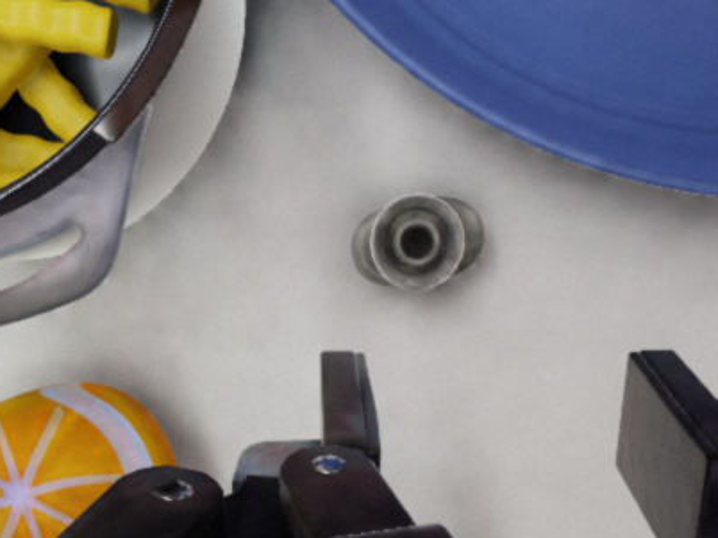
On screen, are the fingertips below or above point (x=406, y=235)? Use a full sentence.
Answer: The fingertips appear below point (x=406, y=235) in the image.
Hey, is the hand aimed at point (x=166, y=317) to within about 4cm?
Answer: no
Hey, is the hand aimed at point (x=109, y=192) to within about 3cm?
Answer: no
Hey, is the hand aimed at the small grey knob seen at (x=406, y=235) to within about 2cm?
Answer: yes
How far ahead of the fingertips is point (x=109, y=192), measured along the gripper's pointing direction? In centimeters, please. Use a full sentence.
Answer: Projected onto the approach axis, the distance from the fingertips to point (x=109, y=192) comes to 1.7cm.
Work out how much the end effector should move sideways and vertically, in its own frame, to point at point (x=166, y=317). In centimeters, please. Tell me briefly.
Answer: Move the gripper 6.4cm left and 1.9cm down.
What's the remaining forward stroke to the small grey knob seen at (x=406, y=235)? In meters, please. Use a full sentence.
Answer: The axial distance from the jaws to the small grey knob seen at (x=406, y=235) is 0.072m.
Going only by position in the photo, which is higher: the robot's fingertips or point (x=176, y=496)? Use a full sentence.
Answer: The robot's fingertips are higher in the photo.
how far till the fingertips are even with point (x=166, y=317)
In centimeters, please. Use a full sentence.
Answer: Moving straight along its axis, the tool tip reaches the level of point (x=166, y=317) after 8.1cm.
